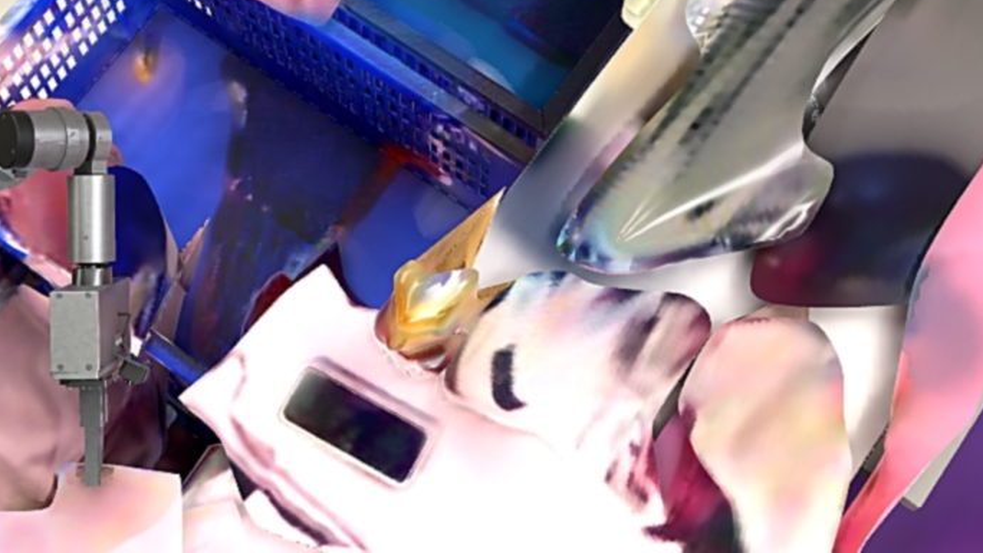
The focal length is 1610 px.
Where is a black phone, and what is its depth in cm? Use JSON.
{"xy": [388, 445], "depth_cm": 163.4}
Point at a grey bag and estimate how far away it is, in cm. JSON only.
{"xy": [749, 101], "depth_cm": 172.5}
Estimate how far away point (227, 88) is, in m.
2.293
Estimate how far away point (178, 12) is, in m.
2.318
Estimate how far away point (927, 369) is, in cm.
161.5
